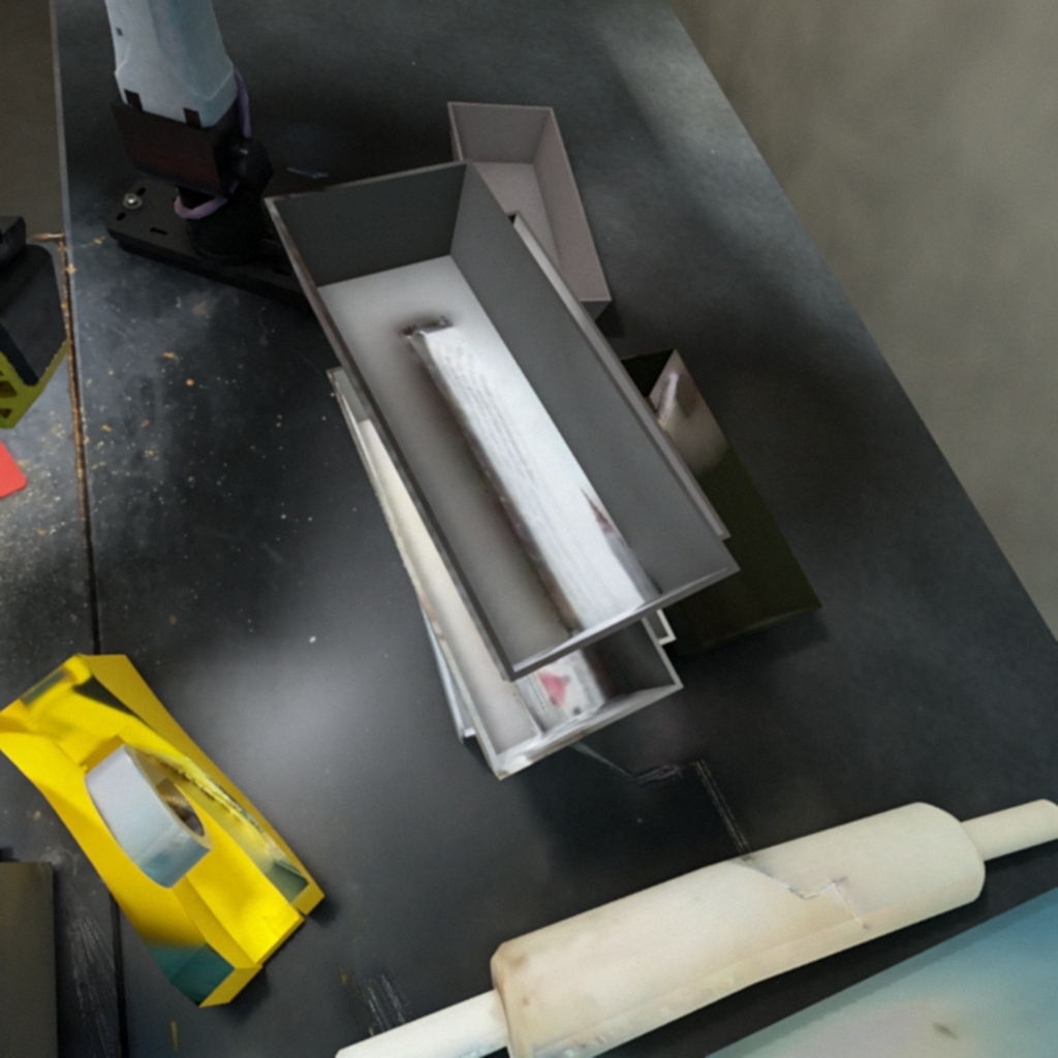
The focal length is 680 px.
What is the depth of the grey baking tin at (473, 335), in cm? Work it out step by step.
True span ≈ 26.2 cm
Edges: (391, 174), (622, 627)
Span in the image = √((622 - 391)² + (627 - 174)²) = 508 px
Distance from the camera = focal length × true span / span in the image = 680 × 26.2 / 508 = 35.1 cm
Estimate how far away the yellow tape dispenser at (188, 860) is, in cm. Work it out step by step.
True span ≈ 20.7 cm
Edges: (49, 674), (264, 961)
Span in the image = √((264 - 49)² + (961 - 674)²) = 359 px
Distance from the camera = focal length × true span / span in the image = 680 × 20.7 / 359 = 39.2 cm
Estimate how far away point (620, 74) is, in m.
0.863
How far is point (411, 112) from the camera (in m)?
0.760
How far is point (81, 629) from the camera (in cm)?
46.9
